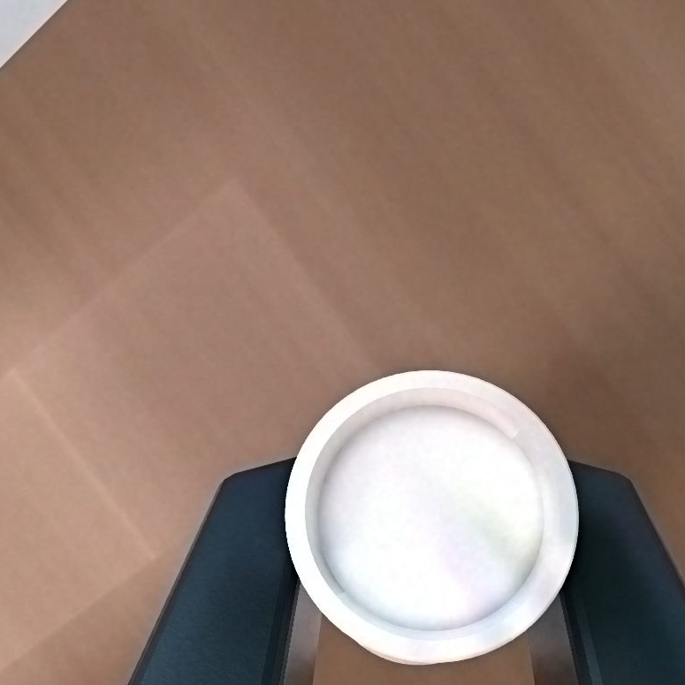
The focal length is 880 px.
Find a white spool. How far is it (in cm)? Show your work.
Pixel: (378, 503)
Endpoints: (327, 412), (536, 620)
Size in the image = √((536 - 327)² + (620 - 412)²) = 295 px
Real size ≈ 2.9 cm
Distance = focal length × real size / size in the image = 880 × 2.9 / 295 = 8.7 cm
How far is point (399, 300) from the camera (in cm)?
16.1
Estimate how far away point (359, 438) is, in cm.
9.3
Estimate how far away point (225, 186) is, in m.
0.164
